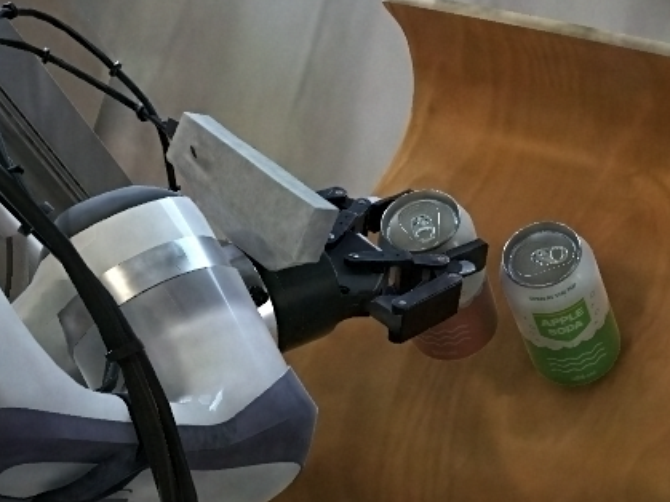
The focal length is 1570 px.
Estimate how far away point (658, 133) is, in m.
1.173
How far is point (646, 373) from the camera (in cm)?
110.7
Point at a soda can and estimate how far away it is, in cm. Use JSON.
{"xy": [560, 294], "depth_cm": 103.4}
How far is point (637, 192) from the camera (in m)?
1.188
